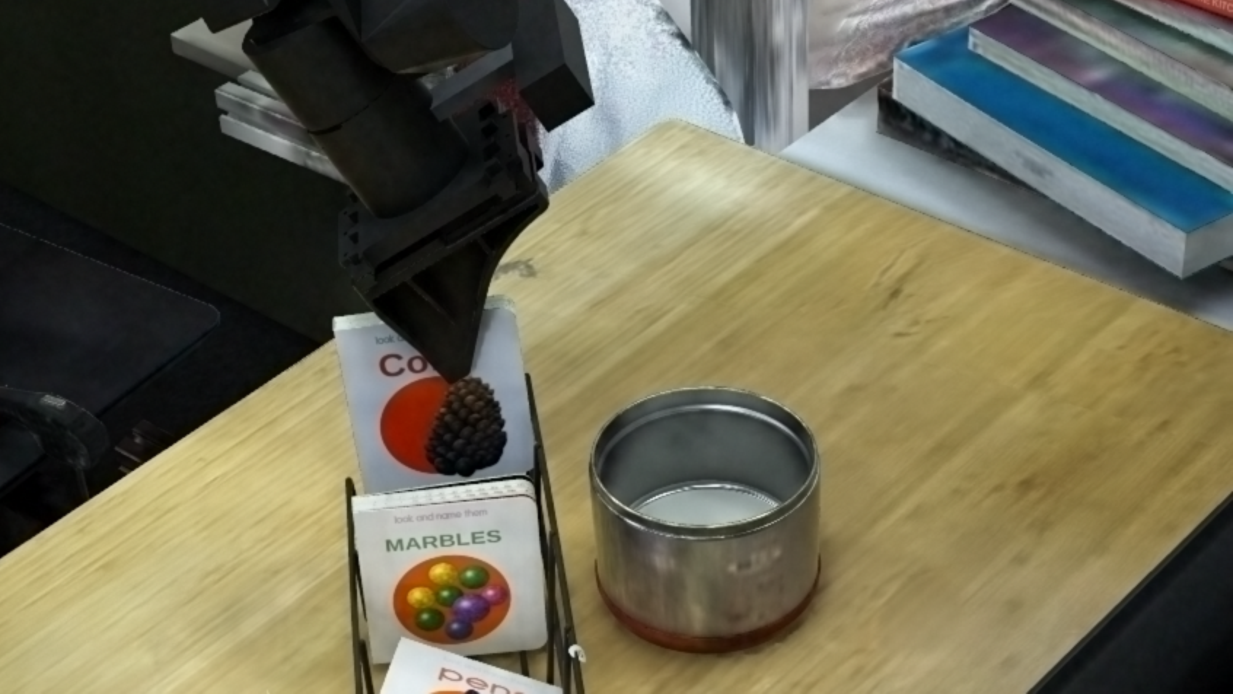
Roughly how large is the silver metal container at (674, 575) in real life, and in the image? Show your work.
Real span ≈ 14.1 cm
Opposite edges: (704, 386), (704, 654)
Span in pixels = 654 - 386 = 268 px
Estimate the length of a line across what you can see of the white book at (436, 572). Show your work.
Real span ≈ 8.9 cm
Opposite edges: (361, 583), (540, 559)
Span in pixels = sqrt((540 - 361)^2 + (583 - 559)^2) = 181 px
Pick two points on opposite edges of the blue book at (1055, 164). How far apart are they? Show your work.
Real span ≈ 6.0 cm
Opposite edges: (1038, 192), (1087, 115)
Span in pixels = sqrt((1087 - 1038)^2 + (192 - 115)^2) = 91 px
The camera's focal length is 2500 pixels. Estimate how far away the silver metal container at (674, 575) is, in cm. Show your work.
Depth = focal length * real span / span in pixels = 2500 * 14.1 / 268 = 131.5 cm
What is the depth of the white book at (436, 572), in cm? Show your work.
Depth = focal length * real span / span in pixels = 2500 * 8.9 / 181 = 122.9 cm
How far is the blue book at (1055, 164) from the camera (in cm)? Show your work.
Depth = focal length * real span / span in pixels = 2500 * 6.0 / 91 = 164.8 cm
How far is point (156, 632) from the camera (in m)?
1.296
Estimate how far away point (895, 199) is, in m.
1.674
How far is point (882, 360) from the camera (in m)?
1.442
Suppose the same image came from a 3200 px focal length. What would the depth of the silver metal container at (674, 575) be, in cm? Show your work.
Depth = focal length * real span / span in pixels = 3200 * 14.1 / 268 = 168.4 cm
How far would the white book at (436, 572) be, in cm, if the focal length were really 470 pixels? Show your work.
Depth = focal length * real span / span in pixels = 470 * 8.9 / 181 = 23.1 cm
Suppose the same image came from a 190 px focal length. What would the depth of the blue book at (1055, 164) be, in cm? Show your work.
Depth = focal length * real span / span in pixels = 190 * 6.0 / 91 = 12.5 cm
